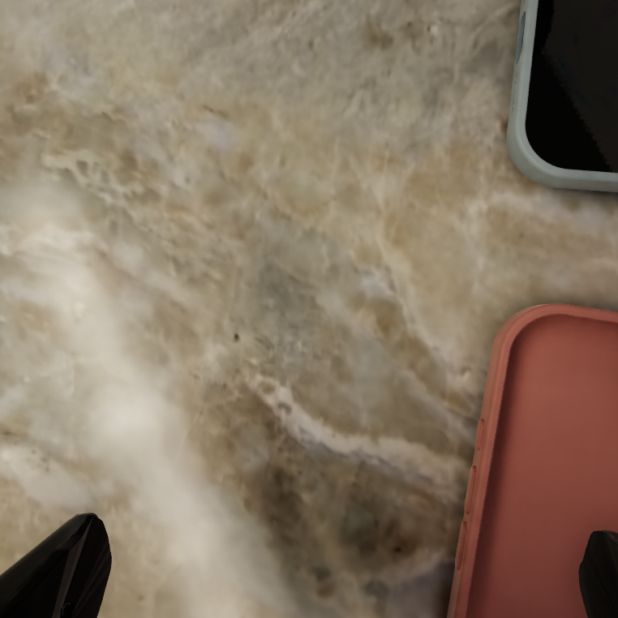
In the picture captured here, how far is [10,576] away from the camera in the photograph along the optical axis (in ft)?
0.260

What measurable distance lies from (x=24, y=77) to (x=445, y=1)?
0.408 ft

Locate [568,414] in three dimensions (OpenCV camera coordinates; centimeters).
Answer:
(6.6, 2.7, 13.3)

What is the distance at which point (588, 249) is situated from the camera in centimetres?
13.8

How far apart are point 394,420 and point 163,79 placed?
117 mm

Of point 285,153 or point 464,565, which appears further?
point 285,153

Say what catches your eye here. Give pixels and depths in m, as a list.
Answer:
- light blue phone case (530, 166): 0.132 m

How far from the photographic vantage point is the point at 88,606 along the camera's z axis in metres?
0.095

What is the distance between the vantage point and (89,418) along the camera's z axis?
0.151 metres

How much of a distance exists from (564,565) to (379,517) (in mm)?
47

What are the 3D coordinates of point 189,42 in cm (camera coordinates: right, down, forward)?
(-3.5, -7.7, 15.2)

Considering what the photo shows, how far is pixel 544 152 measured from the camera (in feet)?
0.427

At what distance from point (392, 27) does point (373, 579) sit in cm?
15.1

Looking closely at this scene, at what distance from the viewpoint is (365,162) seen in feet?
0.476

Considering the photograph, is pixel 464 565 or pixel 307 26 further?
pixel 307 26

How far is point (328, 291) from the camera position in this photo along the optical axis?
0.475 ft

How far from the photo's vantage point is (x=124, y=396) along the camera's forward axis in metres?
0.150
